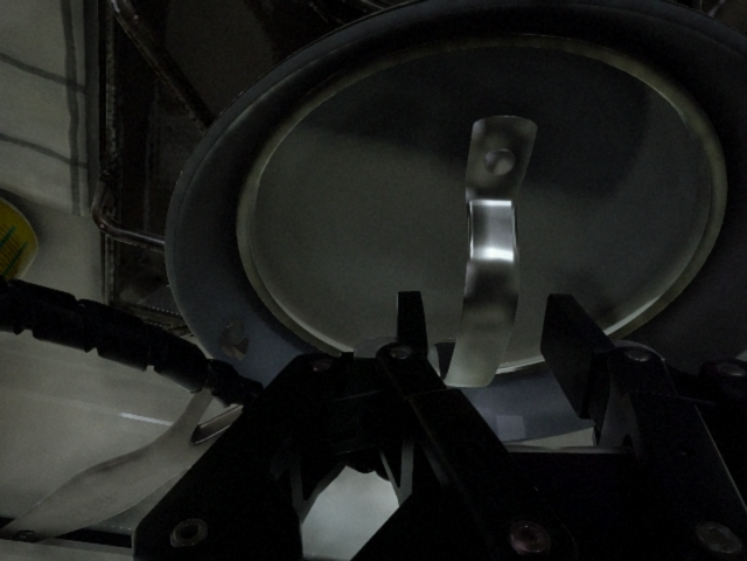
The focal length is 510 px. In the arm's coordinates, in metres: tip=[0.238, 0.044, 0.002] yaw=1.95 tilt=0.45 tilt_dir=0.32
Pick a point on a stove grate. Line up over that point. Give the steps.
Stove grate: pixel (145, 36)
Where the gripper would land: (473, 278)
Offset right in the image ≈ -0.105 m
Offset up in the image ≈ 0.068 m
Image right, in the arm's axes = (cos(yaw), sin(yaw)) = (cos(1.95), sin(1.95)) = (-0.370, 0.929)
Image up, in the arm's axes = (-sin(yaw), cos(yaw)) = (-0.929, -0.370)
Move = offset right · image right + offset up · image up = -0.105 · (-0.370, 0.929) + 0.068 · (-0.929, -0.370) = (-0.024, -0.123) m
New position = tip + move = (0.238, 0.044) + (-0.024, -0.123) = (0.214, -0.079) m
Distance to move = √((-0.024)² + (-0.123)²) = 0.125 m
Lined up before the move (within 0.02 m)? 0.125 ≥ 0.02, so no
